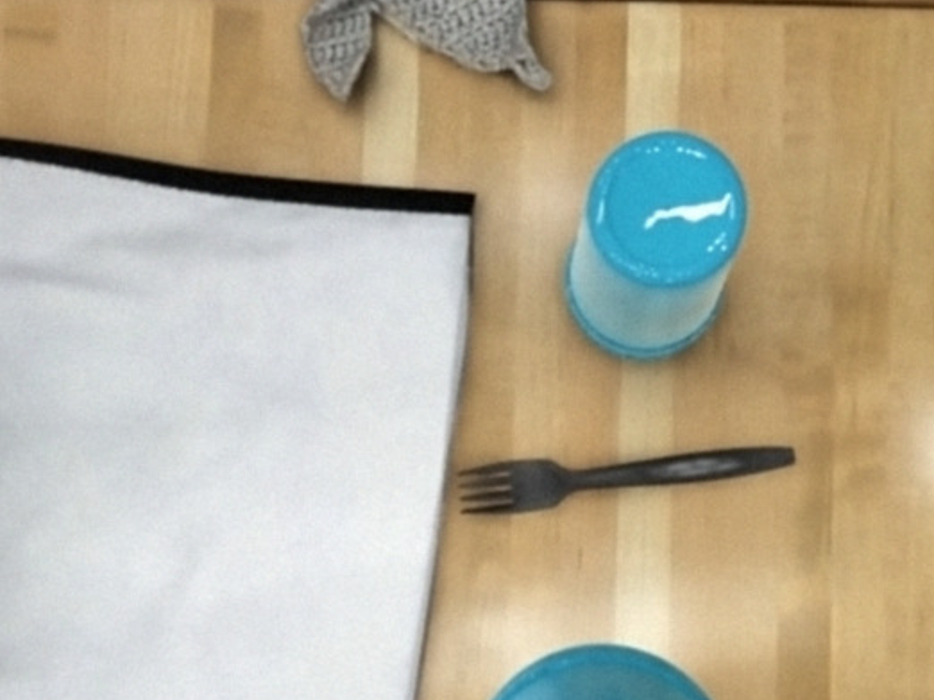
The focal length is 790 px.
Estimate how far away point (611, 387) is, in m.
0.393
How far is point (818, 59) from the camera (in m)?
0.400
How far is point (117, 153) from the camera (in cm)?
39.7
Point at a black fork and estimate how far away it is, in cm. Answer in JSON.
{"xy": [544, 480], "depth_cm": 38.9}
